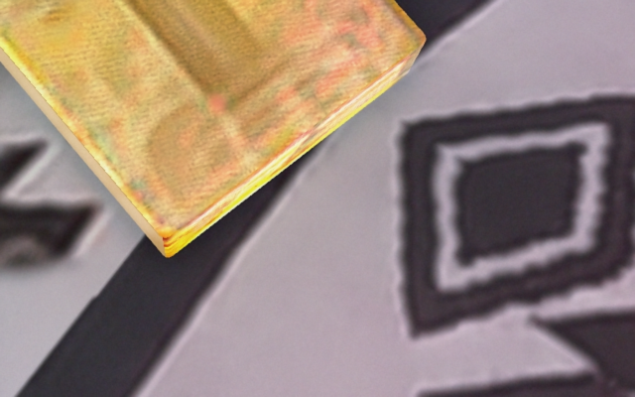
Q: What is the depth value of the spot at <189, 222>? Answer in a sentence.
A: The z-distance from the camera to the spot at <189, 222> is 23.9cm.
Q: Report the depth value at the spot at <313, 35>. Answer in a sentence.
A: The distance from the camera to the spot at <313, 35> comes out to 25.2cm.
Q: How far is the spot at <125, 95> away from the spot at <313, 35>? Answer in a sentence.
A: The spot at <313, 35> lies at a distance from the spot at <125, 95> of about 4.6cm.
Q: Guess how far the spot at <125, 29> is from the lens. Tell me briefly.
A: From the lens, the spot at <125, 29> is about 24.7cm away.
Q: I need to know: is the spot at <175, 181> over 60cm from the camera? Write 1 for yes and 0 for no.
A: 0
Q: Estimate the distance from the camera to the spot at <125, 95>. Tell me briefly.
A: The depth of the spot at <125, 95> is 24.4cm.
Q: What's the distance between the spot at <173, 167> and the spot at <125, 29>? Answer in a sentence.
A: As the crow flies, the spot at <173, 167> to the spot at <125, 29> is 3.4cm.
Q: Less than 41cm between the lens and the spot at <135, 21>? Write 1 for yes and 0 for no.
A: 1
